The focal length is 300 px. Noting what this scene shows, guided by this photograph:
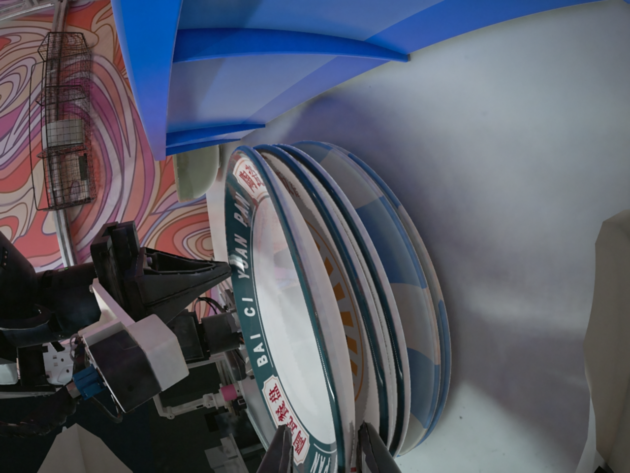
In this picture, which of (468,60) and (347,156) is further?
(347,156)

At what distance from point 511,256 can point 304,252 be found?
65mm

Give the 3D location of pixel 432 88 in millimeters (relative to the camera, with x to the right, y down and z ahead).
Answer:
(43, -54, 94)

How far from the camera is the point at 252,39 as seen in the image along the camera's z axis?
0.070m

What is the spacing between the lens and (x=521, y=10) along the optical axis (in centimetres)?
5.1

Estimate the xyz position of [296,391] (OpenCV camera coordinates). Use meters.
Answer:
(-0.013, 0.106, 0.185)

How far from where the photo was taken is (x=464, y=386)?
101 millimetres

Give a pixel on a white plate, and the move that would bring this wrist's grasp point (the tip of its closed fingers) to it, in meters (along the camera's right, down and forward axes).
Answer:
(306, 329), offset (-0.008, -0.026, 0.050)

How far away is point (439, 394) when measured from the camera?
0.101 metres

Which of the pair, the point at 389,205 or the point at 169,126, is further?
the point at 169,126

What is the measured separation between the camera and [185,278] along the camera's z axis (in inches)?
8.03

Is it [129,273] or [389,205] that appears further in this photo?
[129,273]

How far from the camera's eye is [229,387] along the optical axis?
2.825 feet

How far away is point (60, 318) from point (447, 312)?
242 millimetres

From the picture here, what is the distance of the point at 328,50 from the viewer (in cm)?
8.2

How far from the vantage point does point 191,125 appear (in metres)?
0.197

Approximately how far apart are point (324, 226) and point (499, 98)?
0.276 feet

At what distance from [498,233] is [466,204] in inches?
0.60

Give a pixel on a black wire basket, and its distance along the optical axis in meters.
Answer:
(55, 208), 0.389 meters
